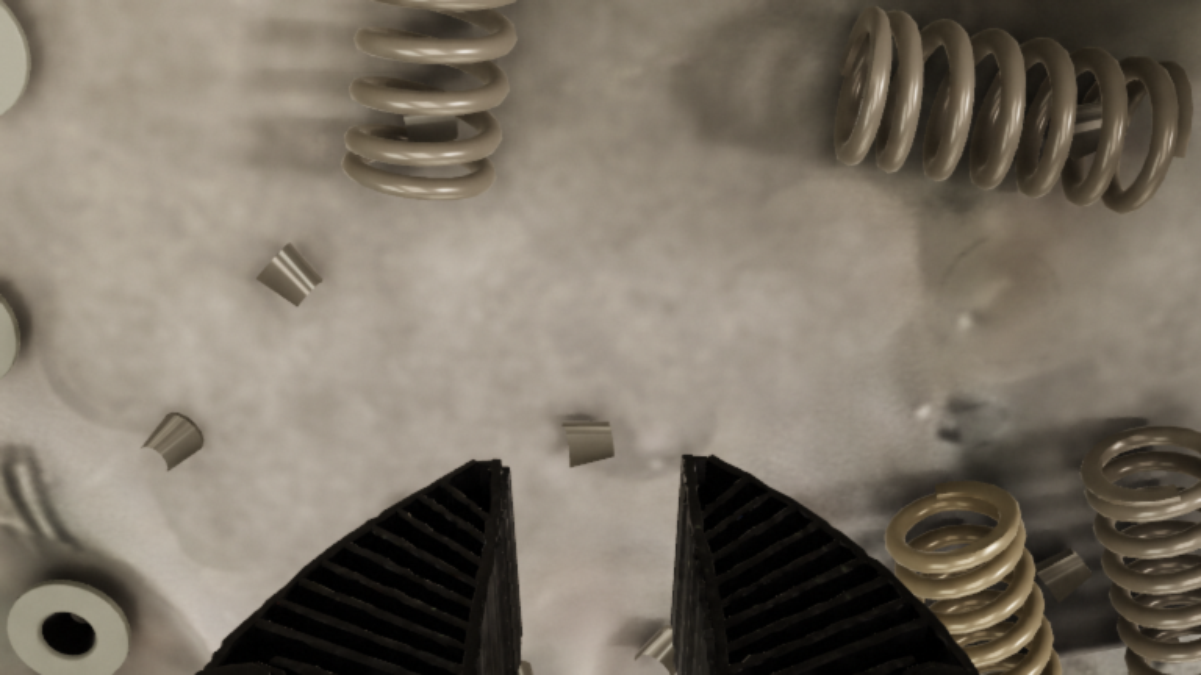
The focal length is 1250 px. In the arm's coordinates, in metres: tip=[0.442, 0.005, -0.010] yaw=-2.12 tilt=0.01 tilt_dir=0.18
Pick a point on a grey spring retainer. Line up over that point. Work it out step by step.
Grey spring retainer: at (74, 642)
Where the gripper would land: (601, 307)
Offset right in the picture ~ -0.111 m
Offset up in the picture ~ -0.074 m
Picture right, in the arm's axes = (cos(yaw), sin(yaw)) = (cos(-2.12), sin(-2.12)) = (-0.522, -0.853)
Picture up, in the arm's axes = (-sin(yaw), cos(yaw)) = (0.853, -0.522)
Move = offset right * picture right + offset up * picture up = -0.111 * (-0.522, -0.853) + (-0.074) * (0.853, -0.522) = (-0.005, 0.133) m
New position = tip + move = (0.442, 0.005) + (-0.005, 0.133) = (0.437, 0.138) m
Length of the move = sqrt((-0.005)**2 + 0.133**2) = 0.133 m
Already lined up (within 0.02 m)? 0.133 >= 0.02, so no
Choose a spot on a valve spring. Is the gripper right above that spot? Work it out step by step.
Valve spring: at (385, 92)
Where the gripper would land: (601, 307)
Offset right in the picture ~ -0.034 m
Offset up in the picture ~ 0.047 m
Picture right, in the arm's axes = (cos(yaw), sin(yaw)) = (cos(-2.12), sin(-2.12)) = (-0.522, -0.853)
Picture up, in the arm's axes = (-sin(yaw), cos(yaw)) = (0.853, -0.522)
Move = offset right * picture right + offset up * picture up = -0.034 * (-0.522, -0.853) + 0.047 * (0.853, -0.522) = (0.058, 0.004) m
New position = tip + move = (0.442, 0.005) + (0.058, 0.004) = (0.500, 0.009) m
Length of the move = sqrt(0.058**2 + 0.004**2) = 0.058 m
Lined up (within 0.02 m)? 0.058 >= 0.02, so no
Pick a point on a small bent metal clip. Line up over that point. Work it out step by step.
Small bent metal clip: at (588, 444)
Where the gripper would land: (601, 307)
Offset right in the picture ~ -0.002 m
Offset up in the picture ~ -0.027 m
Picture right, in the arm's axes = (cos(yaw), sin(yaw)) = (cos(-2.12), sin(-2.12)) = (-0.522, -0.853)
Picture up, in the arm's axes = (-sin(yaw), cos(yaw)) = (0.853, -0.522)
Move = offset right * picture right + offset up * picture up = -0.002 * (-0.522, -0.853) + (-0.027) * (0.853, -0.522) = (-0.022, 0.016) m
New position = tip + move = (0.442, 0.005) + (-0.022, 0.016) = (0.420, 0.021) m
Length of the move = sqrt((-0.022)**2 + 0.016**2) = 0.027 m
Already lined up (within 0.02 m)? 0.027 >= 0.02, so no
